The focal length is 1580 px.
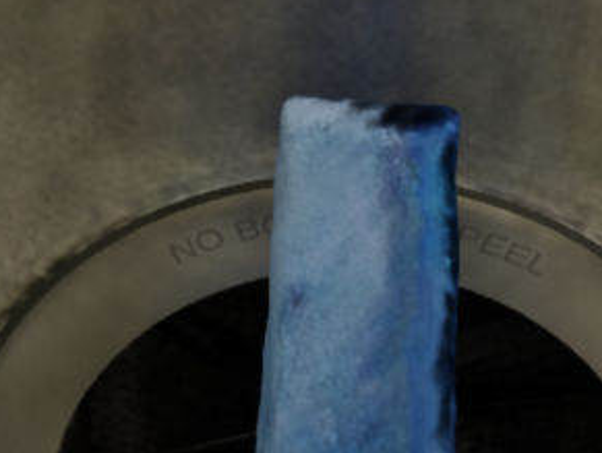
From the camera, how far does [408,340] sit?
148 mm

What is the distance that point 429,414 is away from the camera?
5.68 inches

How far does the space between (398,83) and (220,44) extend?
2.3 centimetres

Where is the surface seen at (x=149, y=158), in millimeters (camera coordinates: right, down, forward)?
(-19, -9, 205)

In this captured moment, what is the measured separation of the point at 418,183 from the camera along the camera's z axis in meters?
0.155

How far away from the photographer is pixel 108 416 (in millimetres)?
258

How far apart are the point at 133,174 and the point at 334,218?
0.058m

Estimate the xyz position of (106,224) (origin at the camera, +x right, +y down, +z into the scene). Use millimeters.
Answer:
(-26, 0, 210)

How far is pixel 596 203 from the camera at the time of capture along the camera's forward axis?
8.03 inches

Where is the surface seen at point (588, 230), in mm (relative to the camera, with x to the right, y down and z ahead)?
(38, 1, 207)

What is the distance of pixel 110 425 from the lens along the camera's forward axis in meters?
0.259

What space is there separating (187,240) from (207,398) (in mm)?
52

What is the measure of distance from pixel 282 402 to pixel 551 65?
0.069 m

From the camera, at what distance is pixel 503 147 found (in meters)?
0.201

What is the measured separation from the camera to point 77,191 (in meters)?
0.207

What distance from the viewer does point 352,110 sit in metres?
0.159
